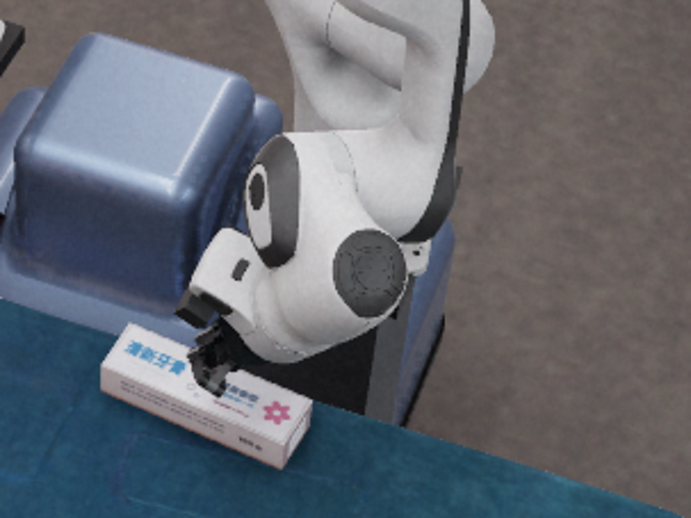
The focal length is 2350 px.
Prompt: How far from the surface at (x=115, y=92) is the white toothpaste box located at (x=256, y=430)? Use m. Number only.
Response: 0.47

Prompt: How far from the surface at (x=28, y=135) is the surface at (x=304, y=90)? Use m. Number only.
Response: 0.38

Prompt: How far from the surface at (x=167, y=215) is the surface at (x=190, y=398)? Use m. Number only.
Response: 0.27

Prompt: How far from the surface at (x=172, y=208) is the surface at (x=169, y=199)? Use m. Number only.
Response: 0.01

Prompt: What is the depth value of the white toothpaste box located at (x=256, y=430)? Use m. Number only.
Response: 2.17

